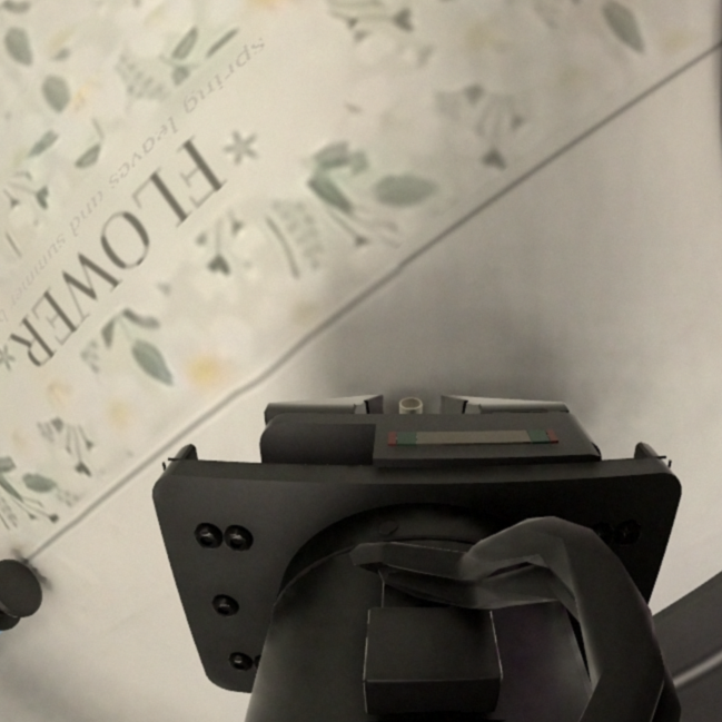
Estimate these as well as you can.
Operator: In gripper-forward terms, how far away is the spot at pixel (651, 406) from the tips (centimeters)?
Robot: Something like 0.9 centimeters.
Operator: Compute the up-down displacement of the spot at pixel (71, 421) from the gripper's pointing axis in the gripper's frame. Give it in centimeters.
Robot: That's 1.2 centimeters down, gripper frame.
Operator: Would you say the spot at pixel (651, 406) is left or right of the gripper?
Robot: It's right for the spot at pixel (651, 406).
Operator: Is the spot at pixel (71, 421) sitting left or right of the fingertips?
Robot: Going by the photo, left.
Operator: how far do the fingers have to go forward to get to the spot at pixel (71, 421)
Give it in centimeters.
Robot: 0.8 centimeters forward.
